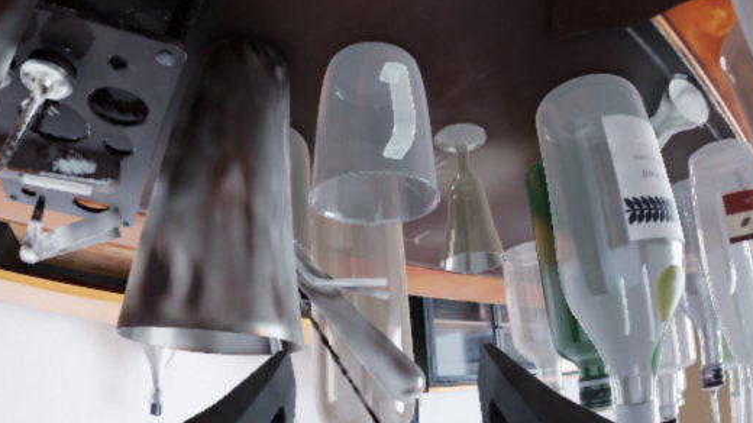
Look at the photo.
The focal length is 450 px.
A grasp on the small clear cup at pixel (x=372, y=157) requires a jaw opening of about 6 cm.
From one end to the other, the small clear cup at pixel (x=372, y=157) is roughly 11 cm.
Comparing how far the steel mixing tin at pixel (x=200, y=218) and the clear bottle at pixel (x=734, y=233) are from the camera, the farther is the clear bottle.
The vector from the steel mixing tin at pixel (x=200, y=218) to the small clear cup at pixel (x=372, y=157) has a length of 8 cm.
